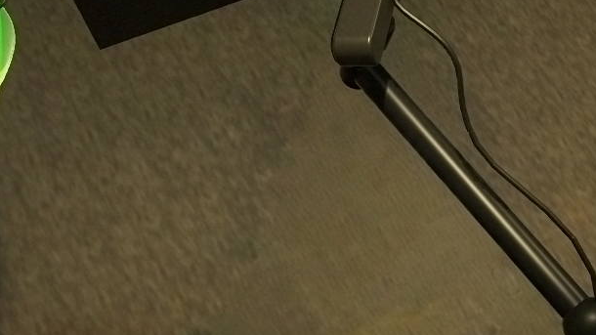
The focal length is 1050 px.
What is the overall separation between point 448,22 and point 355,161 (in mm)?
519

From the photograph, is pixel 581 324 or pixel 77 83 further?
pixel 77 83

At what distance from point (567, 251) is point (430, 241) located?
34.2 centimetres

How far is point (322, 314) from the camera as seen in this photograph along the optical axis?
2.32m

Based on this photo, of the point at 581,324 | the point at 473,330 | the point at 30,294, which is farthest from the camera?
the point at 473,330

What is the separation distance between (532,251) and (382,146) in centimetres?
173.8

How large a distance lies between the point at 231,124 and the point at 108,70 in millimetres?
318

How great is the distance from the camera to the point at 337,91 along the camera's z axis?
102.38 inches

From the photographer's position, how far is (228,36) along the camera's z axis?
261.5 cm

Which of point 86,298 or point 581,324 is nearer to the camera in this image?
point 581,324

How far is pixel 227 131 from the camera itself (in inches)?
97.94

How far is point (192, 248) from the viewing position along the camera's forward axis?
7.651 feet

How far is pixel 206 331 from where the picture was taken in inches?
88.55

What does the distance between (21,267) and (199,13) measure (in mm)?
793

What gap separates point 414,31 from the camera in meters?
2.73

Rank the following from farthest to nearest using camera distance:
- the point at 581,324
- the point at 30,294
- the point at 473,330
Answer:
the point at 473,330
the point at 30,294
the point at 581,324

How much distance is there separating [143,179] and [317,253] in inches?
16.93

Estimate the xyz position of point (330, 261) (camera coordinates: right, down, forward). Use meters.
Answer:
(0.074, 0.213, 2.381)

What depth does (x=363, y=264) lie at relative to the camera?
2.39 meters

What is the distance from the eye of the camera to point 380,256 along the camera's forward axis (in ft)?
7.91

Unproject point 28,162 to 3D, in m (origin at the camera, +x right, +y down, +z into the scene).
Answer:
(-0.603, -0.011, 2.354)

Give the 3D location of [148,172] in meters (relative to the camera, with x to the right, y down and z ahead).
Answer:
(-0.342, 0.011, 2.398)

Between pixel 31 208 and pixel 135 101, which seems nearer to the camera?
pixel 31 208
